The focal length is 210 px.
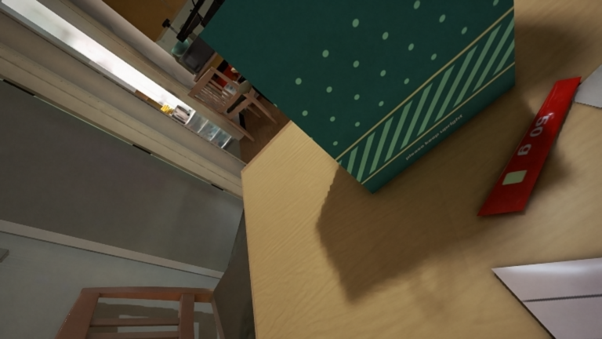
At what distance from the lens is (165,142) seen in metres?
1.568

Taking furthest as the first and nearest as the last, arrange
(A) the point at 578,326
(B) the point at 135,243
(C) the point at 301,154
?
(B) the point at 135,243, (C) the point at 301,154, (A) the point at 578,326

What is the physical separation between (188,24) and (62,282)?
2.992 feet

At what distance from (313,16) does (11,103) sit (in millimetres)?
1822

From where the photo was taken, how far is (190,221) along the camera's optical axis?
1620 millimetres

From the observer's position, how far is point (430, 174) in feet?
0.872

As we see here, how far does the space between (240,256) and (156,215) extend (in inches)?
38.89

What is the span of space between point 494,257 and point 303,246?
23.1 centimetres

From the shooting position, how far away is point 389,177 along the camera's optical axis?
0.293 meters

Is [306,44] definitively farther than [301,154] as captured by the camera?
No

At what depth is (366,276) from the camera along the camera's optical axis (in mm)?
256

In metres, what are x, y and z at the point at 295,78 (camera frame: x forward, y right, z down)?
(0.179, -0.004, -0.076)

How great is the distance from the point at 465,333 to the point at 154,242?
168.3 cm

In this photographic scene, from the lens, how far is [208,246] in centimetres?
166.6

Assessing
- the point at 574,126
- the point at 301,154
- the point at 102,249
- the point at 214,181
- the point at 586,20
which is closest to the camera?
the point at 574,126

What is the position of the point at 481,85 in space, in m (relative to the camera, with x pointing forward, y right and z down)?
(0.237, 0.201, -0.093)

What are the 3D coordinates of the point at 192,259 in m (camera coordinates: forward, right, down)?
(1.547, -0.787, 0.651)

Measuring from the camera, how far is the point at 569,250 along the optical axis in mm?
166

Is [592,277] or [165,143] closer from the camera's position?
[592,277]

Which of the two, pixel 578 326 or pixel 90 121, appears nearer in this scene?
pixel 578 326

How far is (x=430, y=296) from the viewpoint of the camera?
0.681 feet

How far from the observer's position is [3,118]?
1083 millimetres

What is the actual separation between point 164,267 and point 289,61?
1103 millimetres
